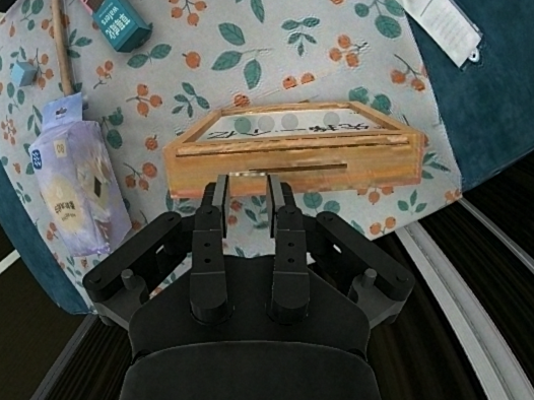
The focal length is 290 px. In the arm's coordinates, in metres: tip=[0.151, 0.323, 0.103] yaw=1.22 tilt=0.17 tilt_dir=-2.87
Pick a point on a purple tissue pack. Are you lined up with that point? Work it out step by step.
Purple tissue pack: pixel (91, 211)
Going straight down, the gripper lands at: (254, 165)
Gap right in the image ≈ -0.264 m
Gap up in the image ≈ -0.129 m
Image right, in the arm's axes = (cos(yaw), sin(yaw)) = (cos(1.22), sin(1.22)) = (0.344, 0.939)
Image up, in the arm's axes = (-sin(yaw), cos(yaw)) = (-0.939, 0.344)
Move = gap right · image right + gap up · image up = -0.264 · (0.344, 0.939) + (-0.129) · (-0.939, 0.344) = (0.030, -0.292) m
New position = tip + move = (0.151, 0.323) + (0.030, -0.292) = (0.181, 0.031) m
Length of the move = √(0.030² + (-0.292)²) = 0.294 m
Lined up (within 0.02 m)? 0.294 ≥ 0.02, so no
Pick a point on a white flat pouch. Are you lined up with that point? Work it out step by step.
White flat pouch: pixel (426, 3)
Going straight down, the gripper lands at: (254, 165)
Gap right in the image ≈ 0.255 m
Gap up in the image ≈ 0.202 m
Image right, in the arm's axes = (cos(yaw), sin(yaw)) = (cos(1.22), sin(1.22)) = (0.344, 0.939)
Image up, in the arm's axes = (-sin(yaw), cos(yaw)) = (-0.939, 0.344)
Move = gap right · image right + gap up · image up = 0.255 · (0.344, 0.939) + 0.202 · (-0.939, 0.344) = (-0.102, 0.309) m
New position = tip + move = (0.151, 0.323) + (-0.102, 0.309) = (0.049, 0.632) m
Length of the move = √((-0.102)² + 0.309²) = 0.325 m
Lined up (within 0.02 m)? 0.325 ≥ 0.02, so no
